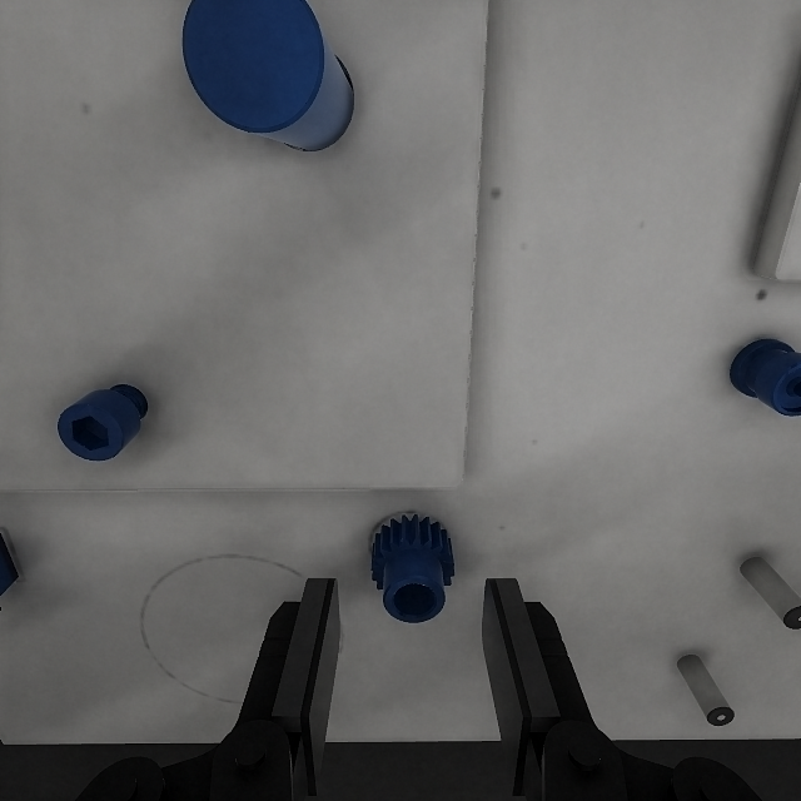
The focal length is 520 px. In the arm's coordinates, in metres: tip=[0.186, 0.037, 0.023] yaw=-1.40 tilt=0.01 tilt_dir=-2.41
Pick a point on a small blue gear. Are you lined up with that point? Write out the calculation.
Small blue gear: at (417, 588)
Going straight down, the gripper lands at: (409, 549)
Offset right in the picture: about 0.002 m
Offset up in the picture: about -0.003 m
Picture right, in the arm's axes = (cos(yaw), sin(yaw)) = (cos(-1.40), sin(-1.40)) = (0.170, -0.985)
Picture up, in the arm's axes = (-sin(yaw), cos(yaw)) = (0.985, 0.170)
Move = offset right * picture right + offset up * picture up = 0.002 * (0.170, -0.985) + (-0.003) * (0.985, 0.170) = (-0.003, -0.002) m
Target = tip + move = (0.186, 0.037) + (-0.003, -0.002) = (0.183, 0.035) m
Distance to move = sqrt((-0.003)^2 + (-0.002)^2) = 0.004 m
Lined up (within 0.02 m)? 0.004 < 0.02, so yes
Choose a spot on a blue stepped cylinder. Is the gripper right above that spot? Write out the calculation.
Blue stepped cylinder: at (776, 361)
Going straight down, the gripper lands at: (409, 549)
Offset right in the picture: about 0.081 m
Offset up in the picture: about 0.061 m
Picture right, in the arm's axes = (cos(yaw), sin(yaw)) = (cos(-1.40), sin(-1.40)) = (0.170, -0.985)
Picture up, in the arm's axes = (-sin(yaw), cos(yaw)) = (0.985, 0.170)
Move = offset right * picture right + offset up * picture up = 0.081 * (0.170, -0.985) + 0.061 * (0.985, 0.170) = (0.074, -0.069) m
Target = tip + move = (0.186, 0.037) + (0.074, -0.069) = (0.260, -0.032) m
Distance to move = sqrt(0.074^2 + (-0.069)^2) = 0.101 m
Lined up (within 0.02 m)? 0.101 >= 0.02, so no
